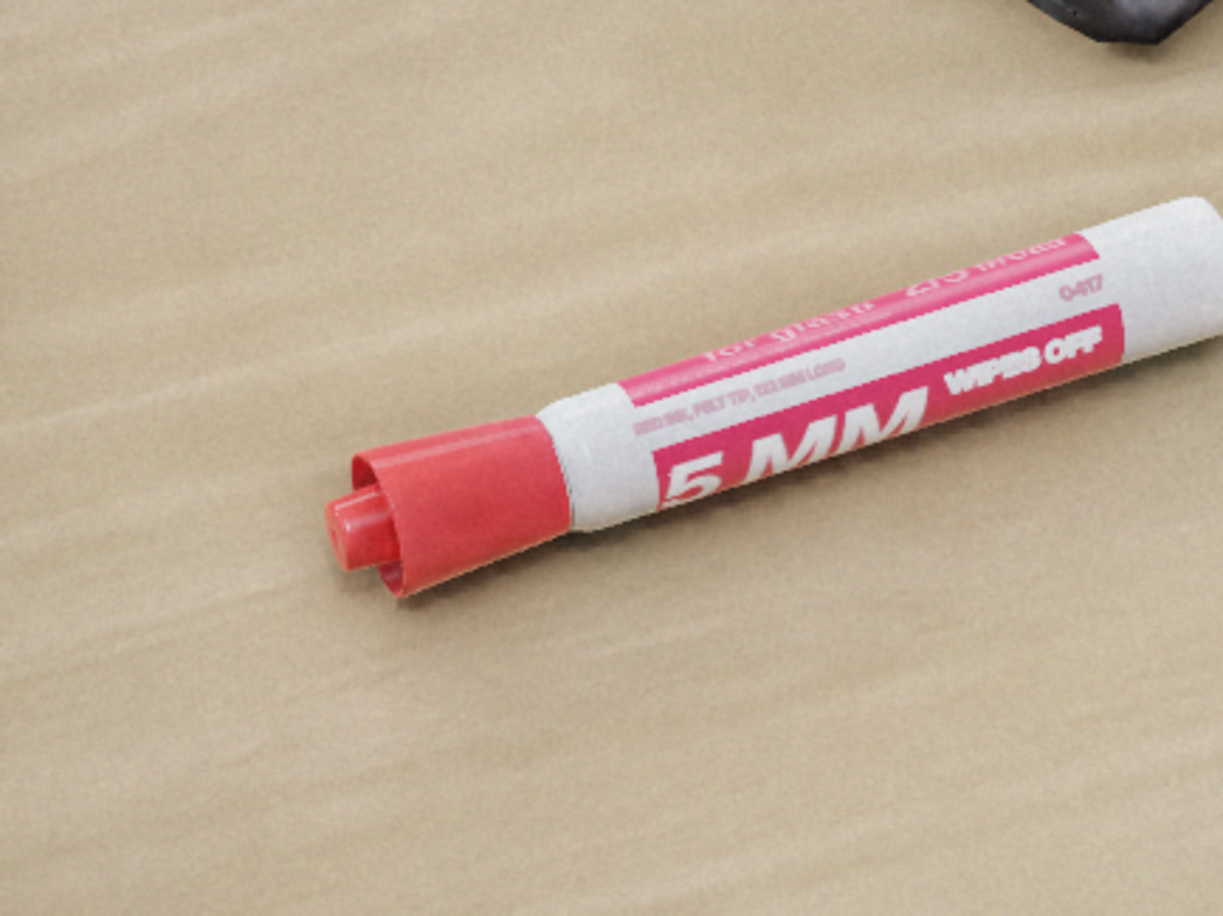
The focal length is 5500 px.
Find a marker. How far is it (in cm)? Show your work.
Pixel: (1184, 263)
Edges: (873, 298), (915, 428)
Size in pixels = √((915 − 873)² + (428 − 298)²) = 137 px
Actual size ≈ 1.7 cm
Distance = focal length × actual size / size in pixels = 5500 × 1.7 / 137 = 68.2 cm
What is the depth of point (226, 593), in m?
0.678
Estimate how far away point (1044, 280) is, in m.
0.695
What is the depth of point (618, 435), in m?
0.677
